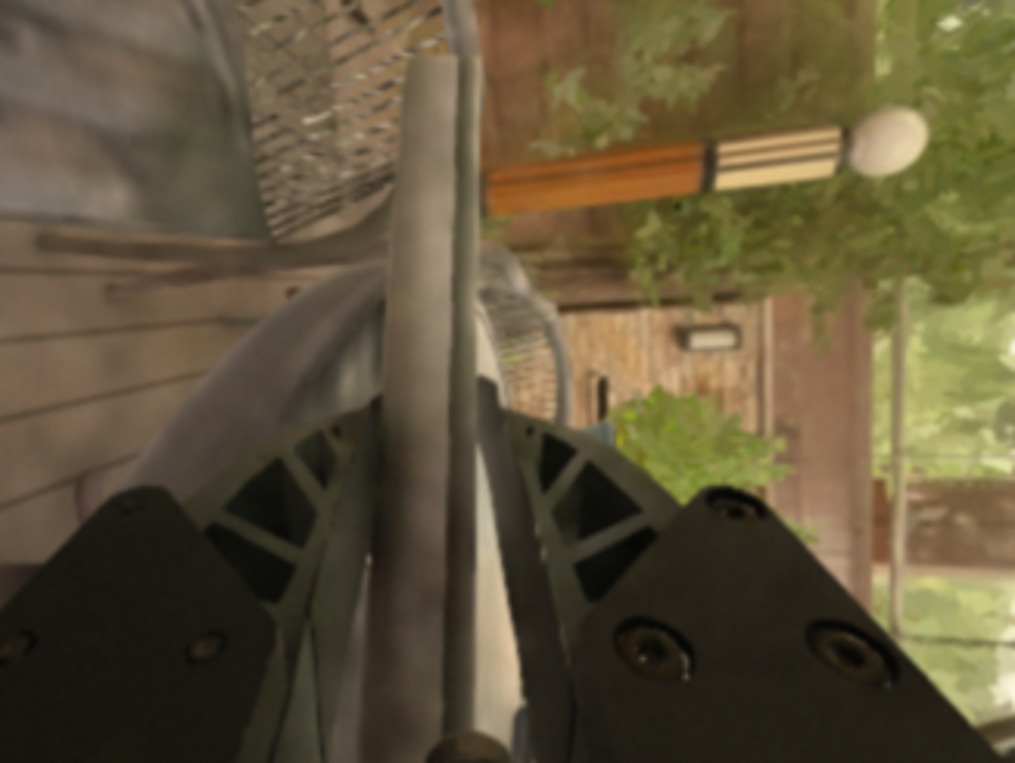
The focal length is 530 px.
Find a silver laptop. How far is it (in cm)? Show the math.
Pixel: (421, 499)
Edge pixels: (380, 424), (475, 430)
Size in the image = √((475 − 380)² + (430 − 424)²) = 95 px
Physical size ≈ 1.8 cm
Depth = focal length × physical size / size in the image = 530 × 1.8 / 95 = 10.0 cm
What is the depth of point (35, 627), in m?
0.044
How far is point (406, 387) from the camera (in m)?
0.101
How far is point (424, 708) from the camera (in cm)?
8.5
